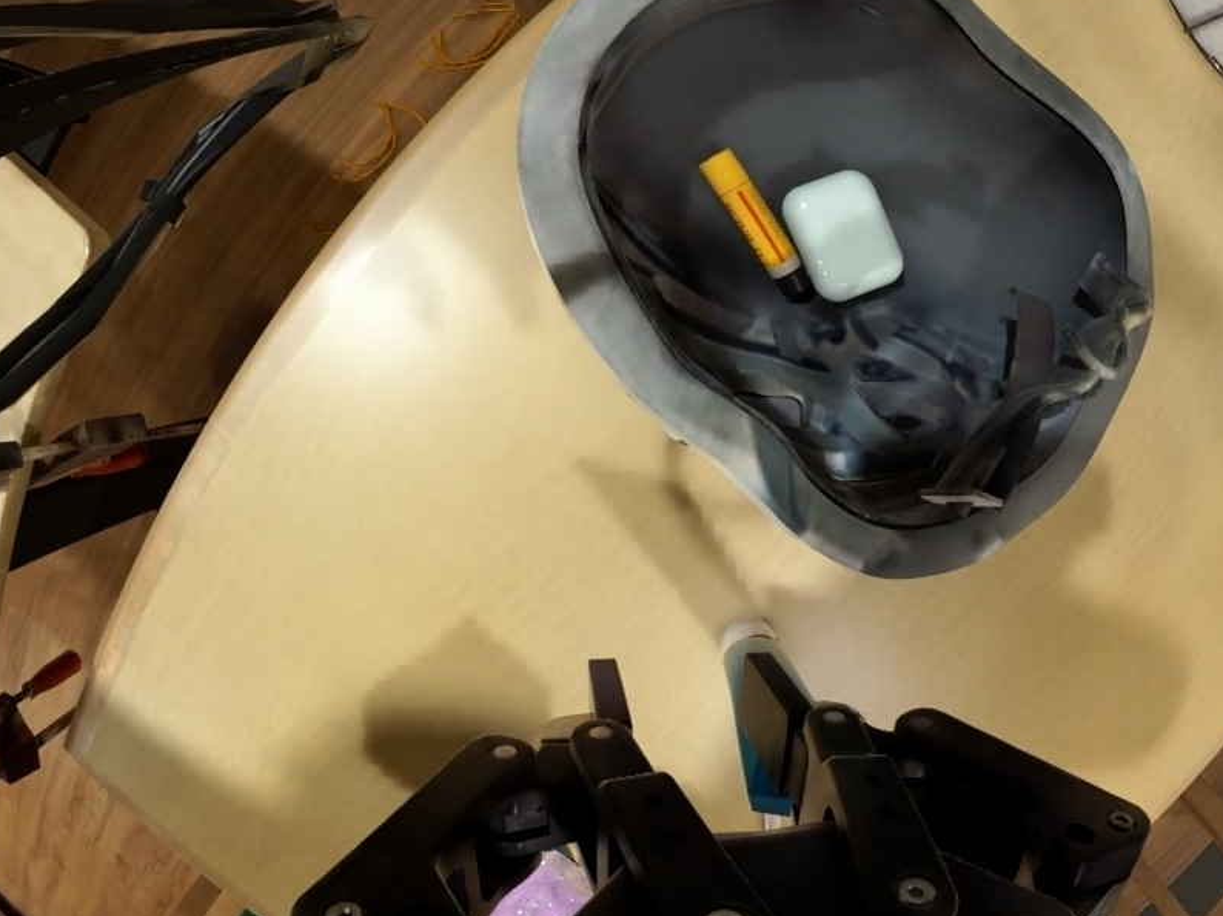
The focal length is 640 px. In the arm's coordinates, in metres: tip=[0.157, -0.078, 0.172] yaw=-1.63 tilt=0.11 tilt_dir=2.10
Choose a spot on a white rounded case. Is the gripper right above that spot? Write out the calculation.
White rounded case: at (838, 236)
Where the gripper would land: (650, 528)
Error right in the picture ≈ 0.076 m
Error up in the picture ≈ 0.140 m
Picture right, in the arm's axes = (cos(yaw), sin(yaw)) = (cos(-1.63), sin(-1.63)) = (-0.059, -0.998)
Picture up, in the arm's axes = (-sin(yaw), cos(yaw)) = (0.998, -0.059)
Move = error right × picture right + error up × picture up = 0.076 × (-0.059, -0.998) + 0.140 × (0.998, -0.059) = (0.135, -0.084) m
Target = tip + move = (0.157, -0.078) + (0.135, -0.084) = (0.292, -0.162) m
Distance to move = √(0.135² + (-0.084)²) = 0.159 m
Lined up (within 0.02 m)? 0.159 ≥ 0.02, so no
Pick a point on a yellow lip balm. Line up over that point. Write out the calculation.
Yellow lip balm: at (752, 211)
Where the gripper would land: (650, 528)
Error right in the picture ≈ 0.038 m
Error up in the picture ≈ 0.148 m
Picture right, in the arm's axes = (cos(yaw), sin(yaw)) = (cos(-1.63), sin(-1.63)) = (-0.059, -0.998)
Picture up, in the arm's axes = (-sin(yaw), cos(yaw)) = (0.998, -0.059)
Move = error right × picture right + error up × picture up = 0.038 × (-0.059, -0.998) + 0.148 × (0.998, -0.059) = (0.145, -0.047) m
Target = tip + move = (0.157, -0.078) + (0.145, -0.047) = (0.302, -0.125) m
Distance to move = √(0.145² + (-0.047)²) = 0.152 m
Lined up before moving (within 0.02 m)? 0.152 ≥ 0.02, so no
